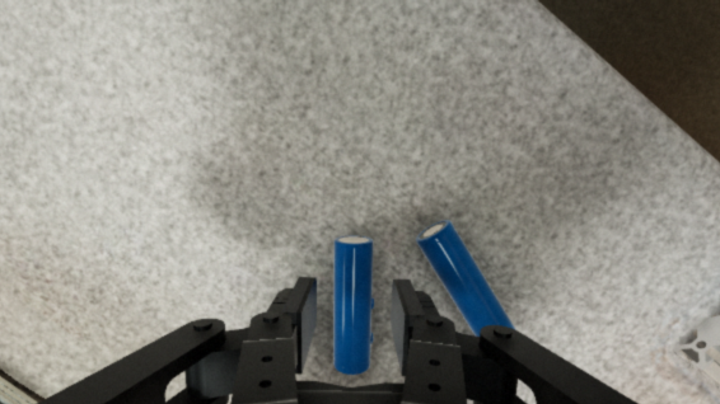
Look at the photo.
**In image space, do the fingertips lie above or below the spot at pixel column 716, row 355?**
above

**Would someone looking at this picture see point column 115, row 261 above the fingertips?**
yes

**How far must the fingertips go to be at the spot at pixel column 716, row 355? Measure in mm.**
178

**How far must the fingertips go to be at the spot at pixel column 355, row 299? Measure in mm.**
17

